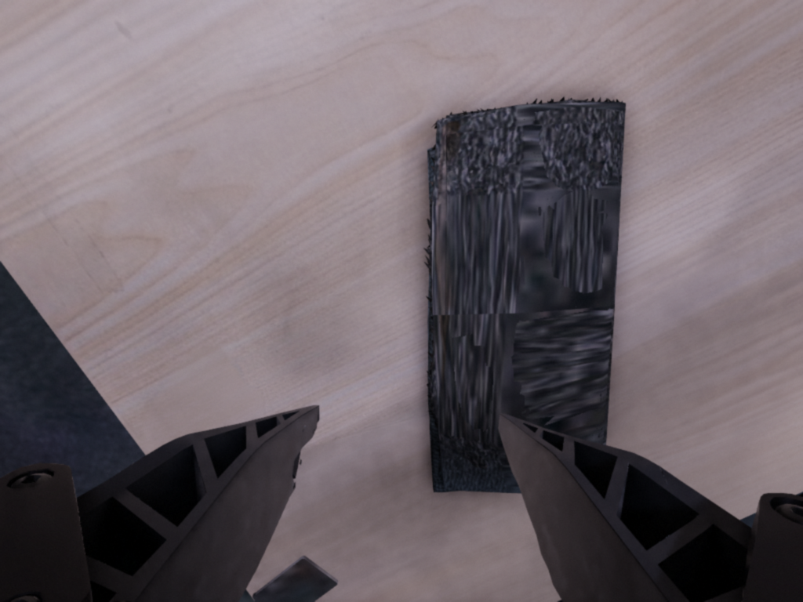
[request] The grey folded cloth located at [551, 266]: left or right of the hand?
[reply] Right
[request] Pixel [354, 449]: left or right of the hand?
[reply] Left
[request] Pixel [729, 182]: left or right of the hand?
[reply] Right
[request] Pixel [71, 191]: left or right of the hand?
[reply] Left
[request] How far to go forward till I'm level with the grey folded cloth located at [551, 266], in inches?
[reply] 1.9 in
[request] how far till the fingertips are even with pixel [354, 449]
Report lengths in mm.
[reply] 60 mm
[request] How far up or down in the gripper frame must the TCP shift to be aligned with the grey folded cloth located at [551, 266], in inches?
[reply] Up: 1.5 in
